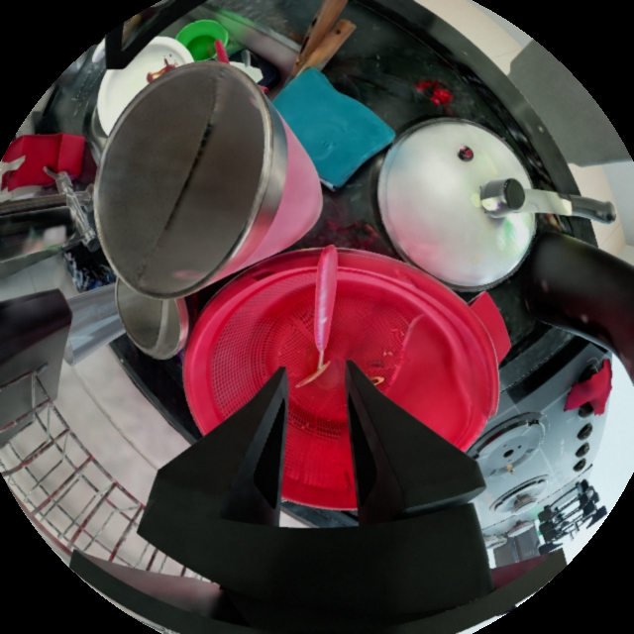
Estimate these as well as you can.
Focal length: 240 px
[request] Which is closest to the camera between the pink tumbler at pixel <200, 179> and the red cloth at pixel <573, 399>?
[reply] the pink tumbler
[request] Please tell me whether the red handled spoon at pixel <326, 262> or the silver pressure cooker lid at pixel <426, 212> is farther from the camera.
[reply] the silver pressure cooker lid
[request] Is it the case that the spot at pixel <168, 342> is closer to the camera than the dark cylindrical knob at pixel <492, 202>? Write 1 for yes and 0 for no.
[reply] 0
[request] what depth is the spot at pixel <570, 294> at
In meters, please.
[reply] about 0.120 m
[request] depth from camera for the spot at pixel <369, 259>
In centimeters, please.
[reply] about 12.5 cm
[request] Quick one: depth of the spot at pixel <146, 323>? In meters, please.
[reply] about 0.183 m
